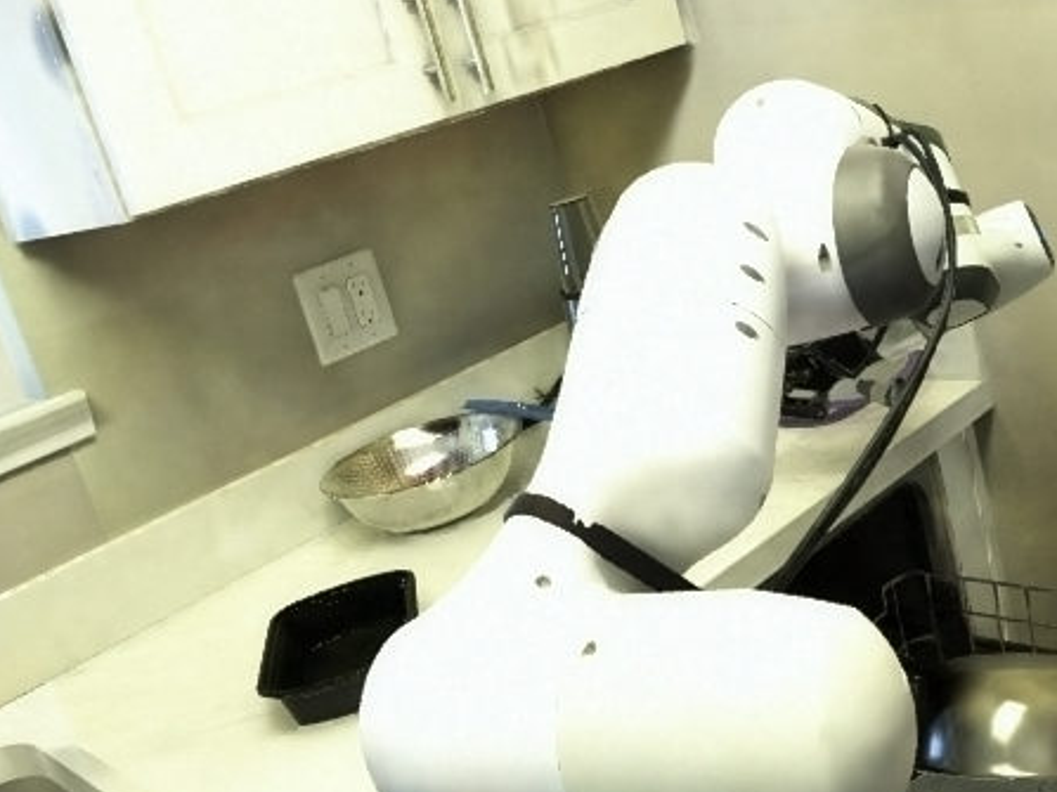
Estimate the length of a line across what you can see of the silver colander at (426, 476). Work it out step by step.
True size ≈ 21.0 cm
Opposite edges: (345, 504), (512, 448)
Size in the image = sqrt((512 - 345)^2 + (504 - 448)^2) = 176 px
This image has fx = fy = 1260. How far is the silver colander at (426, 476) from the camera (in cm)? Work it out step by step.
Depth = focal length * true size / size in the image = 1260 * 21.0 / 176 = 150.3 cm
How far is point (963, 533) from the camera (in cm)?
156.1
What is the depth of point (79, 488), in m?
1.452
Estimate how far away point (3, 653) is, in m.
1.380
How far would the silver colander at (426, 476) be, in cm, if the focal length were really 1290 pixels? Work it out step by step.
Depth = focal length * true size / size in the image = 1290 * 21.0 / 176 = 153.9 cm
